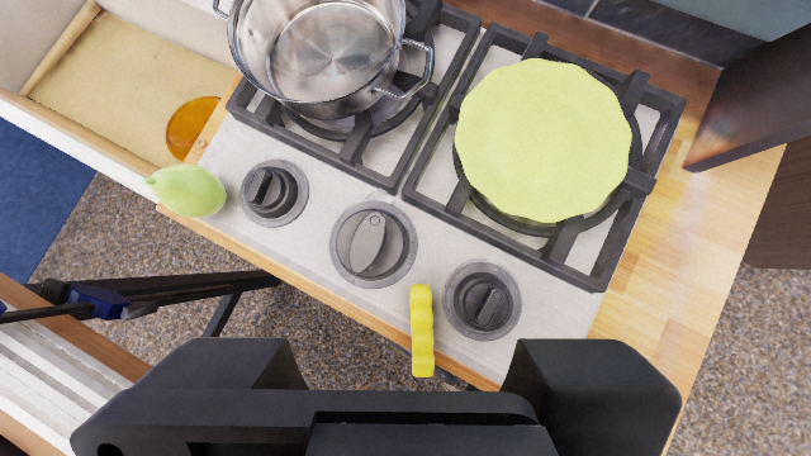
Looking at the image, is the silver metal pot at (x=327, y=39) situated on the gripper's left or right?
For the silver metal pot at (x=327, y=39), it's left.
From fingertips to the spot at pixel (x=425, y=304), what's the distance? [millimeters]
The fingertips are 45 millimeters from the spot at pixel (x=425, y=304).
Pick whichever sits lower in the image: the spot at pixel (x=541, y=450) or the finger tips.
The spot at pixel (x=541, y=450) is lower in the image.
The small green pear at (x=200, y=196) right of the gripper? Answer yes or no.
No.
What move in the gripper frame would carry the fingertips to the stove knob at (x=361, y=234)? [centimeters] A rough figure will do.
Using the gripper's own axes, the move from the fingertips to the stove knob at (x=361, y=234) is 3 centimeters to the left, 7 centimeters up and 4 centimeters forward.
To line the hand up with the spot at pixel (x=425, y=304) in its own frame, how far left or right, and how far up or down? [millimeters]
The in-plane displacement from the gripper axis to the spot at pixel (x=425, y=304) amounts to 9 millimeters to the right and 33 millimeters up.
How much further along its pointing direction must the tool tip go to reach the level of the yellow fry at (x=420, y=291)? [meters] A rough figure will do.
The yellow fry at (x=420, y=291): 0.03 meters.
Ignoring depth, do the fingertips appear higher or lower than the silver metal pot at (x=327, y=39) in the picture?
In the picture, the fingertips appear lower than the silver metal pot at (x=327, y=39).
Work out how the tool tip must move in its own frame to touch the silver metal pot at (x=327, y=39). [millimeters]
Measured from the fingertips in the gripper frame, the silver metal pot at (x=327, y=39) lies 55 millimeters to the left, 189 millimeters up and 96 millimeters forward.
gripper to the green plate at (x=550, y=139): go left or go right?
From what I can see, right.
